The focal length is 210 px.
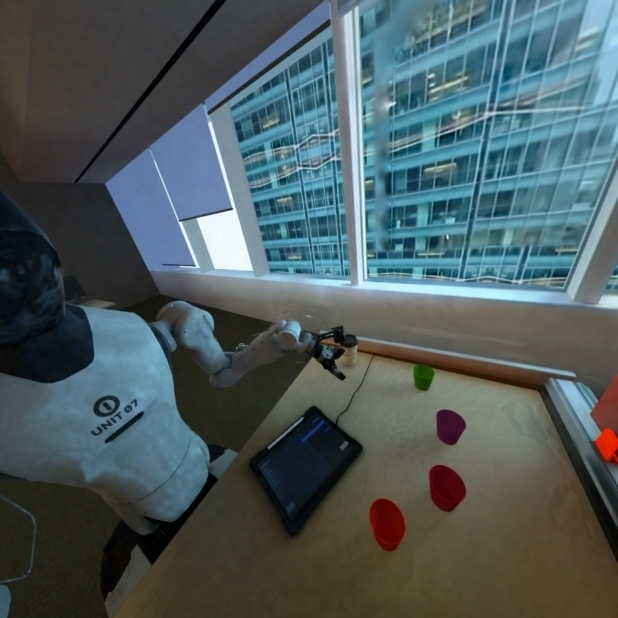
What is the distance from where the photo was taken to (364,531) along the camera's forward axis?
529 millimetres

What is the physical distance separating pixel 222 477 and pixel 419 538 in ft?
1.929

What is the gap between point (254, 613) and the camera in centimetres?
44.4

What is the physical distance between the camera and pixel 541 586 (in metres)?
0.422

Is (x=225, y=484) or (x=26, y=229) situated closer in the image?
(x=26, y=229)

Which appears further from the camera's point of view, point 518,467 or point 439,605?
point 518,467

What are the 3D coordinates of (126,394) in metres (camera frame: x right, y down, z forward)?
(-0.356, 0.166, 0.403)

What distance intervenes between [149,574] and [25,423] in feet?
1.732

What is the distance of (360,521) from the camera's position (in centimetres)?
54.7

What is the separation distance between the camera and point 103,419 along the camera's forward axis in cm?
37.5

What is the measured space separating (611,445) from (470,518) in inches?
15.99

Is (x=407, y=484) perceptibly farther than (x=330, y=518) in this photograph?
Yes

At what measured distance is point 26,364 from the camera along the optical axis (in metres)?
0.337

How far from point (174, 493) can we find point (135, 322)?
1.623 feet

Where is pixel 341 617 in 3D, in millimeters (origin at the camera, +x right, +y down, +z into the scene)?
(67, 632, 425)

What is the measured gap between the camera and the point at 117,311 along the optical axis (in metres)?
0.490

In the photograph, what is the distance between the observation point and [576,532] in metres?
0.477
